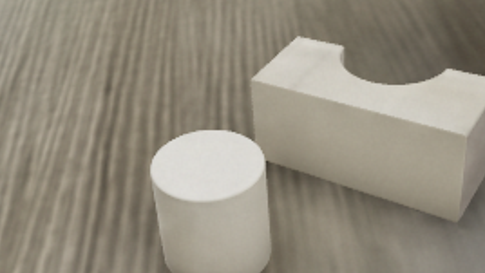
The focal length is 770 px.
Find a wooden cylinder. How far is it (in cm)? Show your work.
Location: (203, 172)
Edge pixels: (157, 213), (267, 205)
Apparent span = √((267 − 157)² + (213 − 205)²) = 110 px
True span ≈ 2.7 cm
Depth = focal length × true span ÷ apparent span = 770 × 2.7 ÷ 110 = 18.9 cm
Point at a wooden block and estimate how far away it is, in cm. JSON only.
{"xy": [379, 136], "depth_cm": 20.5}
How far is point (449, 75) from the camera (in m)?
0.21
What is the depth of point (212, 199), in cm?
18.1
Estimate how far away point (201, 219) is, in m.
0.18
